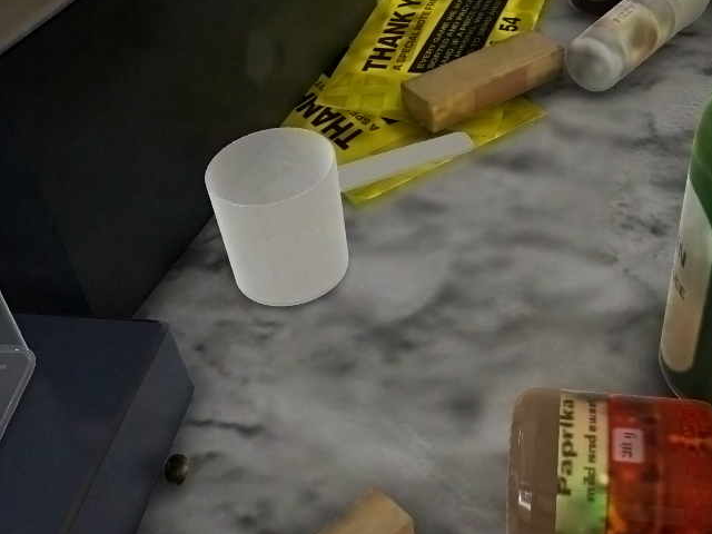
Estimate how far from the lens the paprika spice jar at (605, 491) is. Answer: Around 22.1cm.
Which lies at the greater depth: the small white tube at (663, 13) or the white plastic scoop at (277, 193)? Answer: The small white tube lies farther out.
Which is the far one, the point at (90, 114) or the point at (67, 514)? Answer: The point at (90, 114) lies farther out.
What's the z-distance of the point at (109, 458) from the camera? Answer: Roughly 26.0cm from the viewpoint.
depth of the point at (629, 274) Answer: About 33.1cm from the camera.
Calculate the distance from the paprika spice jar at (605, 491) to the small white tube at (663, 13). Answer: The distance is about 27.4cm.
